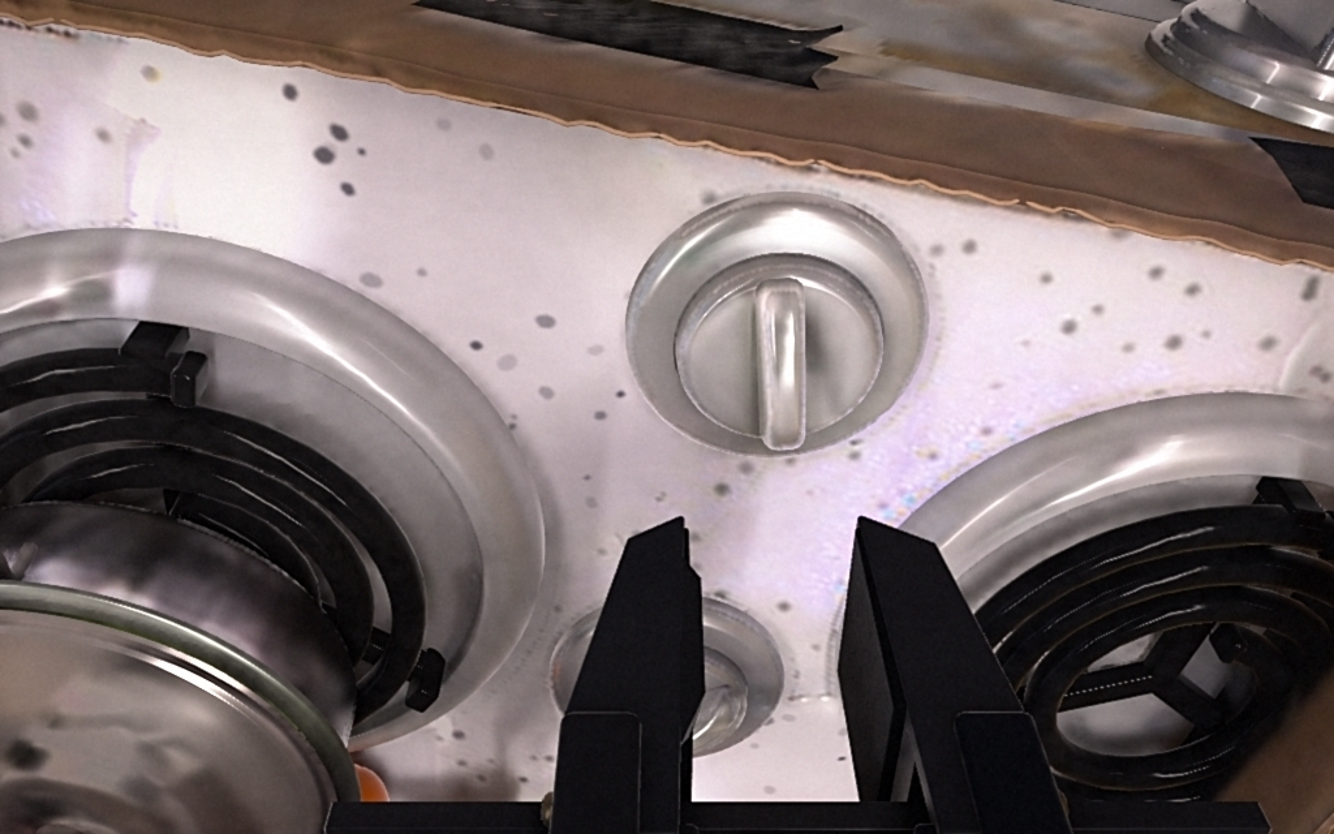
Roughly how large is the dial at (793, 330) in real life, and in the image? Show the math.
Real span ~ 3.4 cm
Edge pixels: (708, 416), (850, 275)
Span in the image = sqrt((850 - 708)**2 + (416 - 275)**2) = 200 px
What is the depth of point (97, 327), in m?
0.181
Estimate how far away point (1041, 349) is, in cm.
19.1
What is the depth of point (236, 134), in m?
0.167
